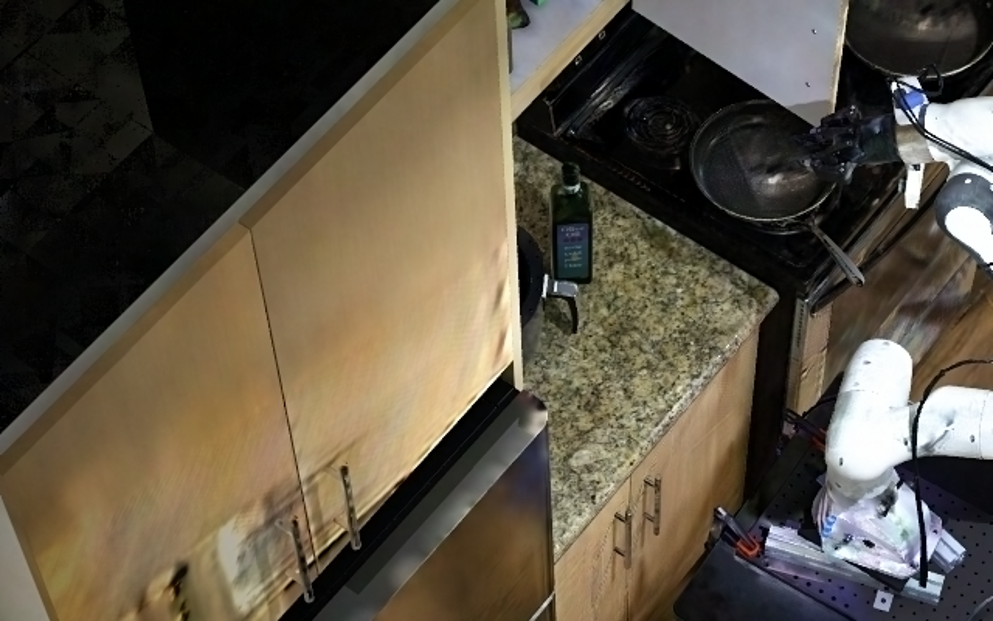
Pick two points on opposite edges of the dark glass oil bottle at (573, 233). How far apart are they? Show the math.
Actual size ≈ 7.3 cm
Edge pixels: (551, 233), (592, 233)
Size in pixels = 592 - 551 = 41 px
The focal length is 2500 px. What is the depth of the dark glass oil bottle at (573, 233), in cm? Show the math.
Distance from the camera = focal length · actual size / size in pixels = 2500 · 7.3 / 41 = 445.1 cm
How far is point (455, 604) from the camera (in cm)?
350.1
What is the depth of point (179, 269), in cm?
258.2
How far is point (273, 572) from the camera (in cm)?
313.3
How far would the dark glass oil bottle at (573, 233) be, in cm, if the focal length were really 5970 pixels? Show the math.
Distance from the camera = focal length · actual size / size in pixels = 5970 · 7.3 / 41 = 1063.0 cm
